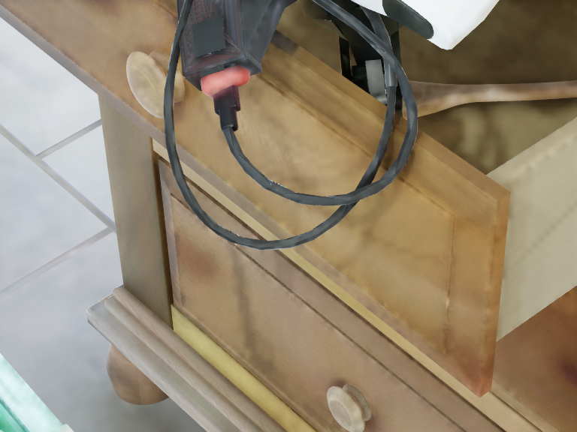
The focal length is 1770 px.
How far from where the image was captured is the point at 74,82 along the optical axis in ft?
7.113

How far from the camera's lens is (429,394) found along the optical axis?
1366 millimetres

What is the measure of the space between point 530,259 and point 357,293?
109mm

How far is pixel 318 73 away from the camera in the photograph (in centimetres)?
96.7

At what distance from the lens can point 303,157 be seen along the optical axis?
100.5cm

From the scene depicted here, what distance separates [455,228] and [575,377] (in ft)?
0.996

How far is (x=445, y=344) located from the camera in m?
0.984

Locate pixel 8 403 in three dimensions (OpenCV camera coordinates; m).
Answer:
(-0.124, 0.083, 0.785)

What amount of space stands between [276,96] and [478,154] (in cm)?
17.7

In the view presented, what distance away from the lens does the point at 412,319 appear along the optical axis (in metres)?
0.997

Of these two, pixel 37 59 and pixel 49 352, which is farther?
pixel 37 59

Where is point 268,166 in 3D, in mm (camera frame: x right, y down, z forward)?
(-12, -29, 1042)

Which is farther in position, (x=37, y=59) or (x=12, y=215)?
(x=37, y=59)

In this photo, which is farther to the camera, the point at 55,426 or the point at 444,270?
the point at 444,270

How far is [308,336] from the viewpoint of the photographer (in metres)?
1.473

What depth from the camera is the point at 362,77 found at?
103.3cm

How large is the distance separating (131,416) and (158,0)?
2.645 feet

